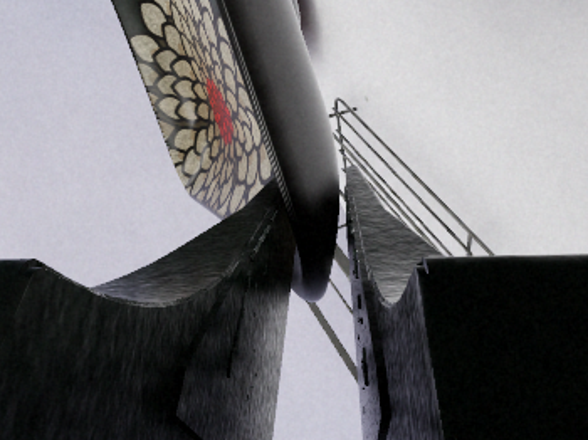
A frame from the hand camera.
> Has the black square plate at (x=200, y=52) got more than 10 cm of space between it and the camera?
(A) No (B) Yes
(B) Yes
> Please compute the straight-line distance between the point at (x=526, y=103) and the black square plate at (x=200, y=52).
(A) 18.3 cm (B) 10.0 cm
(A) 18.3 cm
> depth of the point at (x=568, y=106)
(A) 15.1 cm (B) 46.9 cm (C) 26.6 cm (D) 82.6 cm
(C) 26.6 cm
> please estimate depth for the point at (x=219, y=128)
(A) 47.2 cm (B) 25.4 cm (C) 163.2 cm (D) 87.8 cm
(B) 25.4 cm
> How far does the point at (x=508, y=69) lie from the point of view of this shot?
(A) 29.4 cm (B) 93.1 cm (C) 16.6 cm (D) 52.4 cm
(A) 29.4 cm
> Along the viewing direction, how far away is the point at (x=358, y=202)?
(A) 10.9 cm (B) 32.3 cm (C) 18.7 cm
(A) 10.9 cm
> Compute the depth of the point at (x=252, y=244) in camera coordinates.
(A) 9.2 cm (B) 44.1 cm (C) 96.5 cm (D) 20.2 cm
(A) 9.2 cm
